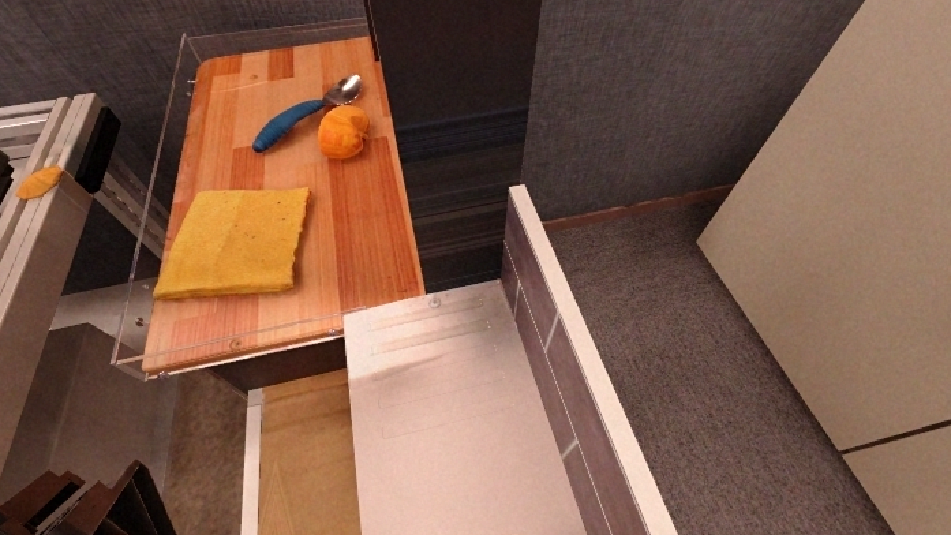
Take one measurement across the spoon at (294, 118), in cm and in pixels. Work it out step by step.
Actual size ≈ 13.6 cm
Edges: (252, 143), (361, 81)
Size in pixels = √((361 − 252)² + (143 − 81)²) = 125 px
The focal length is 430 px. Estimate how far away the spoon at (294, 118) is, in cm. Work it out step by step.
Distance = focal length × actual size ÷ size in pixels = 430 × 13.6 ÷ 125 = 46.8 cm
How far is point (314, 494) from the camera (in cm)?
32.5
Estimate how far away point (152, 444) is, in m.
0.590
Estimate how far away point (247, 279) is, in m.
0.327
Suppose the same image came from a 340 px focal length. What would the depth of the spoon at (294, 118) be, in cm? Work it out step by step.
Distance = focal length × actual size ÷ size in pixels = 340 × 13.6 ÷ 125 = 37.0 cm
